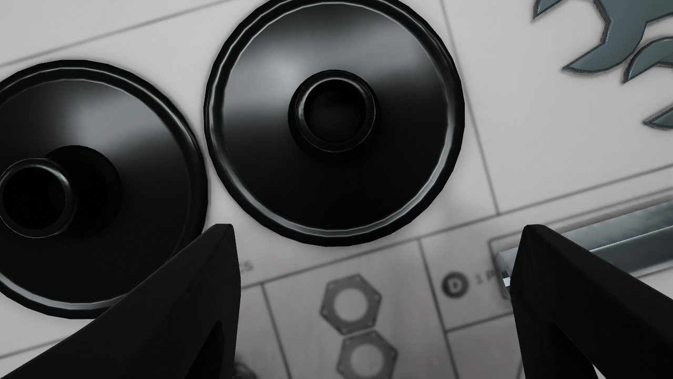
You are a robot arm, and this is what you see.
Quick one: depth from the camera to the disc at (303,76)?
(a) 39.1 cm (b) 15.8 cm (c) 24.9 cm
(b)
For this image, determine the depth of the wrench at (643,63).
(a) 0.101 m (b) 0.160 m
(b)
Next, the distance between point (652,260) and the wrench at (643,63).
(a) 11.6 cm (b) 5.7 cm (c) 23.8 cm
(b)
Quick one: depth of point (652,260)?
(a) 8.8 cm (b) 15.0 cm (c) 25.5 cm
(b)
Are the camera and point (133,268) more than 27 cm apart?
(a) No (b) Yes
(a)
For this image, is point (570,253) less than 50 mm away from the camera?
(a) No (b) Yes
(a)
